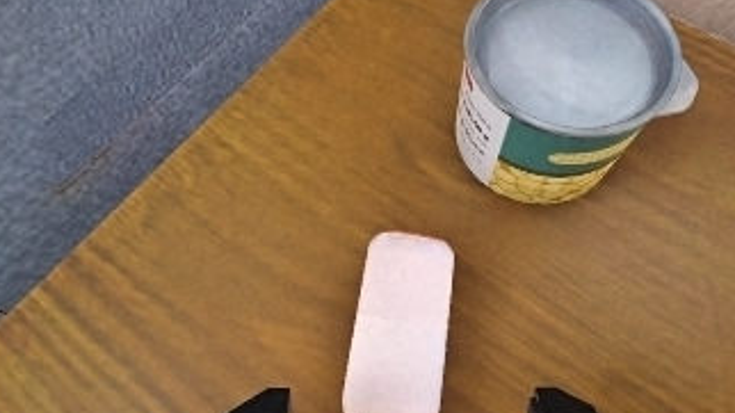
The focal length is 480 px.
the corn can at (532, 169) depth from viewpoint (cm):
15.7
the spot at (295, 279) camera depth (cm):
18.3
the spot at (304, 126) minus the spot at (594, 37) depth (cm):
5.6
farther-by the spot at (325, 206) vs the spot at (665, 51) (cm):
5.2
